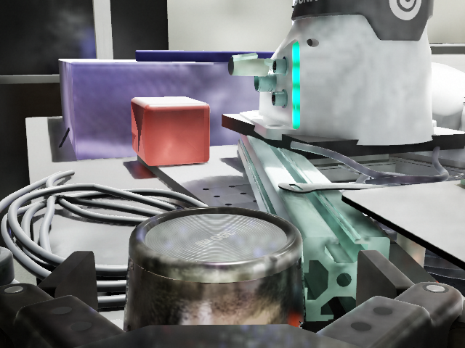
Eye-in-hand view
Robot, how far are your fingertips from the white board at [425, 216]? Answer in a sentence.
The distance separating the white board at [425, 216] from the fingertips is 99 mm.
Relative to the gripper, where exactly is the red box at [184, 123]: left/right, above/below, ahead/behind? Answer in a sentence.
For the tool tip to get to the red box at [184, 123], move it 50 mm to the left, 42 mm up and 365 mm forward.
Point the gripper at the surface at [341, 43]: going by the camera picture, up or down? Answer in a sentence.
To point straight at the surface at [341, 43], the robot's hand shifts in its camera picture up.
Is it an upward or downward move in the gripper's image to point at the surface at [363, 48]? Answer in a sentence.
As shown by the wrist cam, the gripper reaches the surface at [363, 48] in aim by moving up.
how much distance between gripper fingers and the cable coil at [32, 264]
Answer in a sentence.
The gap between the jaw tips and the cable coil at [32, 264] is about 148 mm.
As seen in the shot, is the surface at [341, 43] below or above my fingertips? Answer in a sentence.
In the shot, the surface at [341, 43] is above the fingertips.
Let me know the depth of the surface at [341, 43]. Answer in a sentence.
By my estimate, the surface at [341, 43] is 406 mm from the camera.
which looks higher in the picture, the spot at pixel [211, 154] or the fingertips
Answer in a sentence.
The spot at pixel [211, 154] is higher in the picture.
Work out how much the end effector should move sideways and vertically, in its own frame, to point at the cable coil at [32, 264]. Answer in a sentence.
It's 109 mm to the left and 30 mm down in the gripper's frame.
